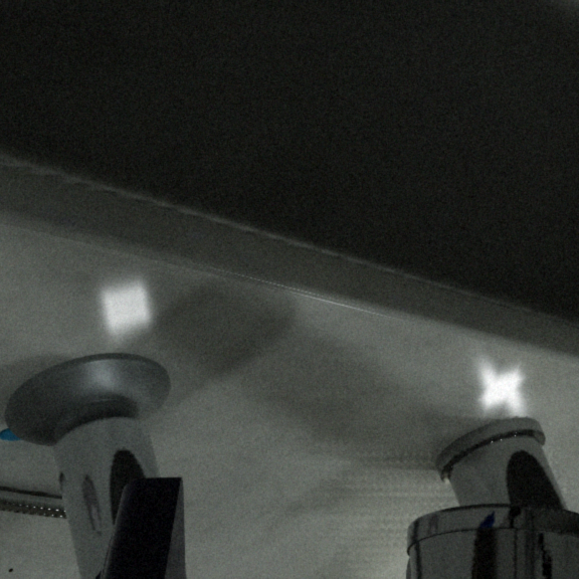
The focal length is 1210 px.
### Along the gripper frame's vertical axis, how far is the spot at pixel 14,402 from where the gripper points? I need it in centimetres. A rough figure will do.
Move the gripper 6 cm down.

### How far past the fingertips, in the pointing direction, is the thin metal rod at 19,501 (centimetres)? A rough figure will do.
I'd say 23 cm.

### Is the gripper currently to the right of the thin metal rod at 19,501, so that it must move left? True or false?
True

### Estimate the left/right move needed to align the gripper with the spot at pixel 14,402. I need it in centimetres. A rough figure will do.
11 cm to the left, approximately.

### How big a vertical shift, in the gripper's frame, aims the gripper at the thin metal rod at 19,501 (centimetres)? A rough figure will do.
Should be 11 cm down.

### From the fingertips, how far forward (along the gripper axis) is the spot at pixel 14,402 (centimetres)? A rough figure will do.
19 cm more.

